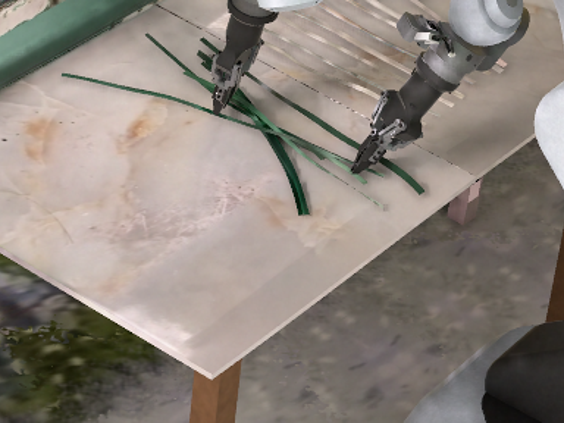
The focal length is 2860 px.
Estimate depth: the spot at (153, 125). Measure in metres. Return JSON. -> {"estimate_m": 4.02}
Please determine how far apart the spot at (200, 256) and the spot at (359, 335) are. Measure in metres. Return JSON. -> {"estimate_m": 0.95}
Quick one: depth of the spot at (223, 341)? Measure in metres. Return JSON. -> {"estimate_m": 3.65}
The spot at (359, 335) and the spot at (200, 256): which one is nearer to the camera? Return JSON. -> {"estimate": "spot at (200, 256)"}
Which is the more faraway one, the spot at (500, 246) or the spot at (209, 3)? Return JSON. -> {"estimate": "spot at (500, 246)"}
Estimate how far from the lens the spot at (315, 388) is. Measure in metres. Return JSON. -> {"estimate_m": 4.58}
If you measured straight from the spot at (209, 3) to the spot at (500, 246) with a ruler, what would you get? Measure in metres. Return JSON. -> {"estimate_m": 0.91}
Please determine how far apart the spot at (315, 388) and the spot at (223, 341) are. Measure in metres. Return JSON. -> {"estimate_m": 0.94}
